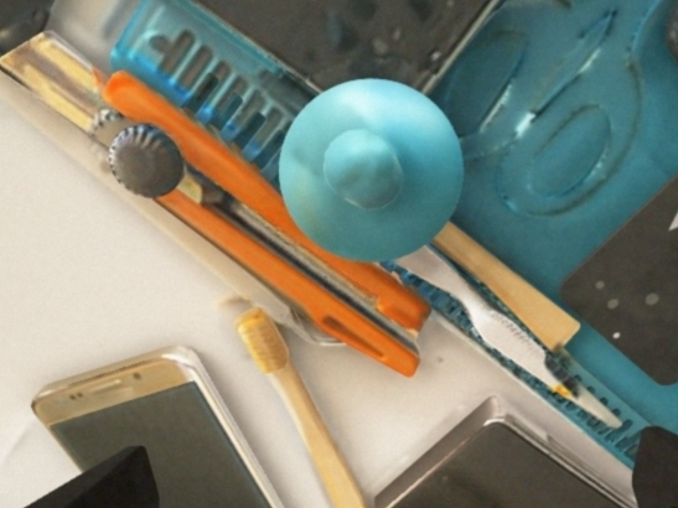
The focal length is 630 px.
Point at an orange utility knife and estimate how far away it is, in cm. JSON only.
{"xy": [295, 269], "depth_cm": 22.1}
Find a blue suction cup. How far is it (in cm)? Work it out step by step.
Position in the image: (387, 205)
Endpoints: (278, 170), (463, 170)
Apparent size = 463 - 278 = 185 px
Actual size ≈ 5.6 cm
Depth = focal length · actual size / apparent size = 630 · 5.6 / 185 = 19.1 cm
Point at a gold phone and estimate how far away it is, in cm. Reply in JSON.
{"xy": [205, 480], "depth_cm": 26.6}
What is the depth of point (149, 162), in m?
0.19
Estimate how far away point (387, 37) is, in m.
0.18
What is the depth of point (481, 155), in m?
0.21
